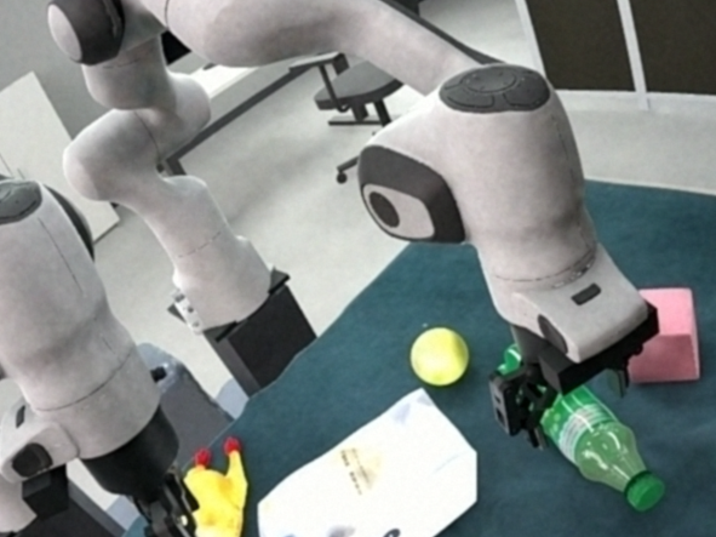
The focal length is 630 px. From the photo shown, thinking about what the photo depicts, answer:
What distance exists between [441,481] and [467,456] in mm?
31

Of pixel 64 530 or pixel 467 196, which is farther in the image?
pixel 64 530

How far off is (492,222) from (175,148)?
655 millimetres

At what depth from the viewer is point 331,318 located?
2.250 metres

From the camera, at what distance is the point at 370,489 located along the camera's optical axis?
0.515 m

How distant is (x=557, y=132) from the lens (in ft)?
1.199

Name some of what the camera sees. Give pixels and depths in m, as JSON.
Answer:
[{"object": "yellow ball", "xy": [435, 360], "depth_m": 0.694}, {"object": "white package", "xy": [376, 512], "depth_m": 0.502}]

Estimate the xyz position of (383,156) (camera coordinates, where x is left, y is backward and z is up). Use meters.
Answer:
(-0.017, -0.441, 0.079)

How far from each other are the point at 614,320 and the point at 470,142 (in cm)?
15.0

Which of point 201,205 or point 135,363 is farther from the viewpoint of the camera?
point 201,205

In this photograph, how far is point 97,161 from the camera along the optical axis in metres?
0.829

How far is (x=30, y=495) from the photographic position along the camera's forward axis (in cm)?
36.9

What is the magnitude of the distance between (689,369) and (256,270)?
2.300 feet

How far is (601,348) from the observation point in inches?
15.36

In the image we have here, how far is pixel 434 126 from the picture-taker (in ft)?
1.294

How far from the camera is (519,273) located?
1.361 ft

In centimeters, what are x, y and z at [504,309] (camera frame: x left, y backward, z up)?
(-10.8, -45.2, -3.0)

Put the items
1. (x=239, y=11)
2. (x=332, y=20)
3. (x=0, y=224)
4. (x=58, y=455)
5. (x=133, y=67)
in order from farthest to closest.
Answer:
1. (x=133, y=67)
2. (x=332, y=20)
3. (x=239, y=11)
4. (x=58, y=455)
5. (x=0, y=224)
